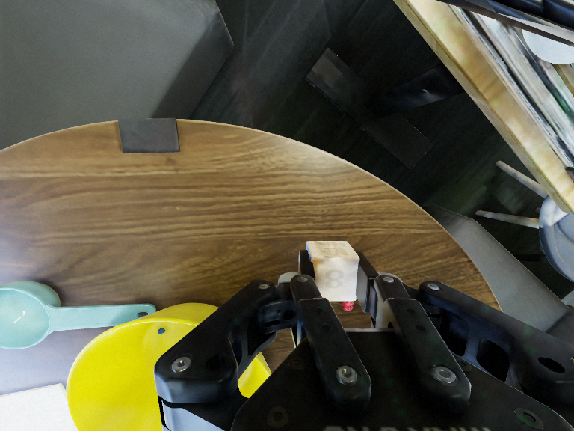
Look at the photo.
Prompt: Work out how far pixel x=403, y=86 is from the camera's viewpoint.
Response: 724 millimeters

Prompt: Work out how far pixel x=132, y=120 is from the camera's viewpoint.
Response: 208 millimeters

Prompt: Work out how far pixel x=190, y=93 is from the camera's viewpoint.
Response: 982 millimeters

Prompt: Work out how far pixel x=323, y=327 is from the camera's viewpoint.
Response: 82 millimeters

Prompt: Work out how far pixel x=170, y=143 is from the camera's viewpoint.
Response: 213 millimeters

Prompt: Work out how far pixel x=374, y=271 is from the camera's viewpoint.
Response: 135 millimeters

